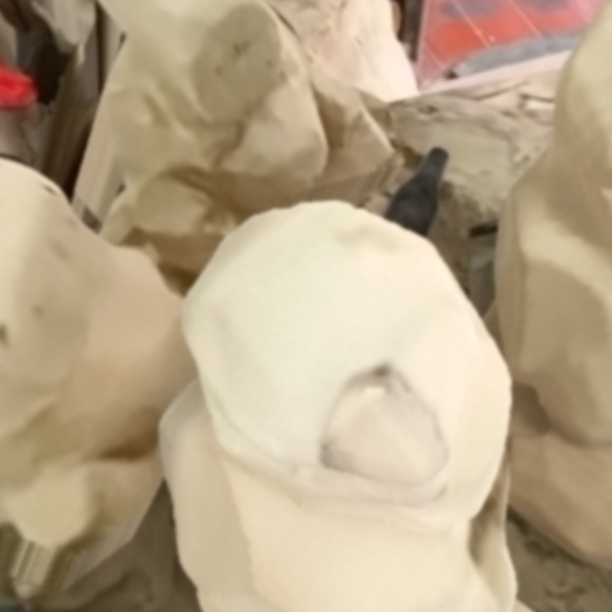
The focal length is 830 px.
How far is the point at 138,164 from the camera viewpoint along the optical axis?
1.080ft

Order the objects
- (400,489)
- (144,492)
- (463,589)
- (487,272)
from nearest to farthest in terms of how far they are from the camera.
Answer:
(400,489)
(463,589)
(144,492)
(487,272)

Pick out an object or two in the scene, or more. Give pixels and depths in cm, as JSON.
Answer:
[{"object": "pale figurine", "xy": [335, 313], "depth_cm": 13.4}]

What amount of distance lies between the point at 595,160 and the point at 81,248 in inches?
5.99

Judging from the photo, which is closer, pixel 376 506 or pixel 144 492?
pixel 376 506

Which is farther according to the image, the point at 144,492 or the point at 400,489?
the point at 144,492

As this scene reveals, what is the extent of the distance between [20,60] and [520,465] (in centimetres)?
73.3

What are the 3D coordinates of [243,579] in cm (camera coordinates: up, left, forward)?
(-5.7, 1.3, 17.3)

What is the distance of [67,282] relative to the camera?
0.25 metres

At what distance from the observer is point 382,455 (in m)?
0.14

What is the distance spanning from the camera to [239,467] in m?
0.17

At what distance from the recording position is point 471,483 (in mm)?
145

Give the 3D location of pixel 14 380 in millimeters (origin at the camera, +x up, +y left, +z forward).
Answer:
(-22, 87, 253)

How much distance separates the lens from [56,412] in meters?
0.26

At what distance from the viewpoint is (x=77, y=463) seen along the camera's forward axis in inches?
10.29

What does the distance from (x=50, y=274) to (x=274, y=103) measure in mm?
139

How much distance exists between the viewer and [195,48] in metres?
0.32
